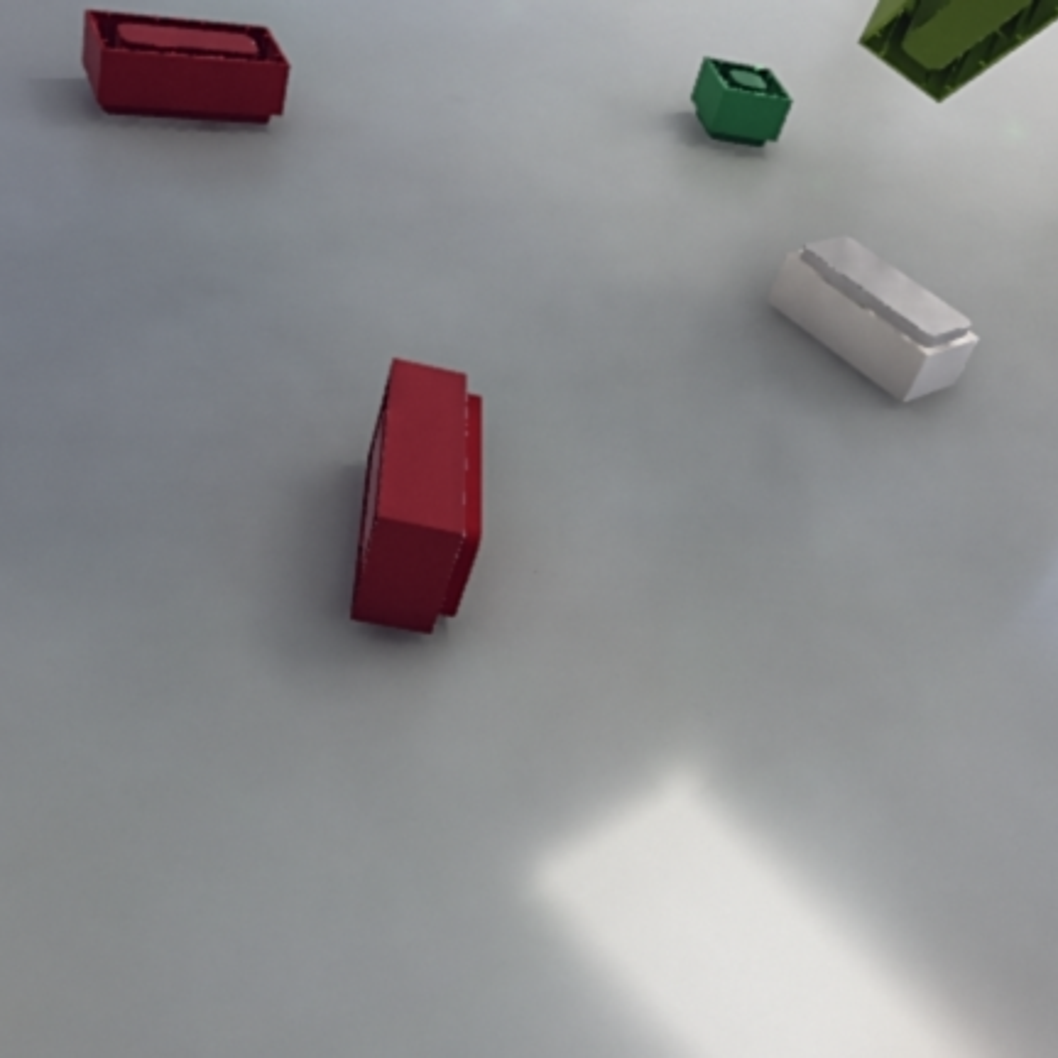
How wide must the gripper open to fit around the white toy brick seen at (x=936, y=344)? 0.037 m
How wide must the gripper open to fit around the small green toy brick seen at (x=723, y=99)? 0.045 m
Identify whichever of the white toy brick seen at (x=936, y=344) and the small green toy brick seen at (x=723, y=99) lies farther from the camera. the small green toy brick
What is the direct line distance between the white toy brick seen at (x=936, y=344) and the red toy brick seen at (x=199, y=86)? 0.261 m
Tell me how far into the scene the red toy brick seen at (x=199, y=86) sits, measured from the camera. 0.481 m
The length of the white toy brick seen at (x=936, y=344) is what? 0.071 m
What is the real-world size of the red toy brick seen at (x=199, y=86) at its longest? 0.070 m
